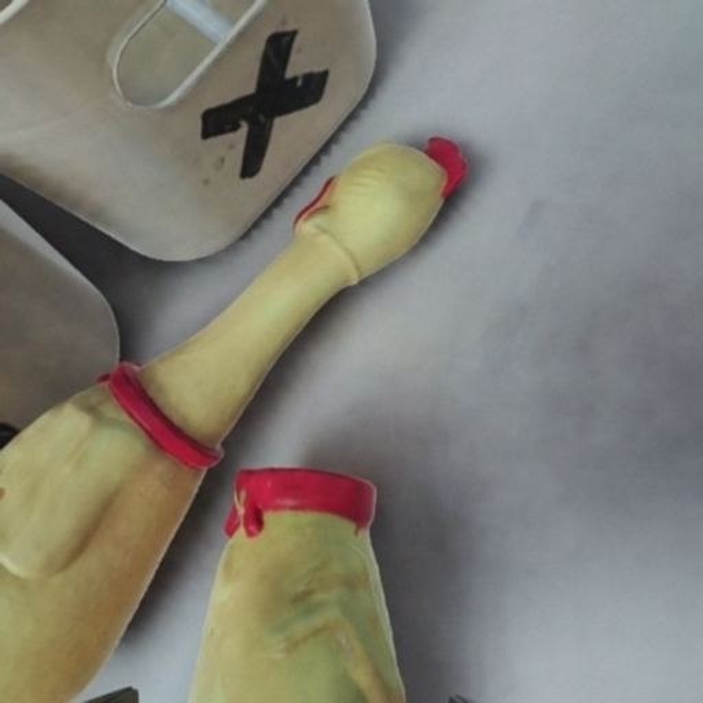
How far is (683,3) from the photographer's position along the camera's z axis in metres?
0.252

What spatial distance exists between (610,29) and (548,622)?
243mm

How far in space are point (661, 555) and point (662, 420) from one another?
46 mm

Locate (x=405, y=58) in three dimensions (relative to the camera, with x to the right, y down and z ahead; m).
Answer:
(0.025, -0.138, 0.278)

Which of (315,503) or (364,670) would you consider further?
(315,503)

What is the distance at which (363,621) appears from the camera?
0.166 m

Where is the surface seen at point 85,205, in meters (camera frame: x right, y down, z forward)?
(-0.094, -0.052, 0.210)

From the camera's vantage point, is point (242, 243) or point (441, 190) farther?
point (242, 243)

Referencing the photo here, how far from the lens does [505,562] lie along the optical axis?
0.699ft

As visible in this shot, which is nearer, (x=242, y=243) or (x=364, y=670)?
(x=364, y=670)

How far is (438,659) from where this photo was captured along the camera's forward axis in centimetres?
21.0

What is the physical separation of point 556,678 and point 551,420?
3.45 inches

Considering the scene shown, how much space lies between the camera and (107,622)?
0.195 m

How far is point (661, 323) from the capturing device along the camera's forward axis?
0.725ft

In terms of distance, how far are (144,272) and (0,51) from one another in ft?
0.487

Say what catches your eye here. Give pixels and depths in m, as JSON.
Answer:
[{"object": "yellow rubber chicken", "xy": [66, 586], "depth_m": 0.181}]

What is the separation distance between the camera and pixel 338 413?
242 millimetres

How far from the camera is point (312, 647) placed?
0.160 meters
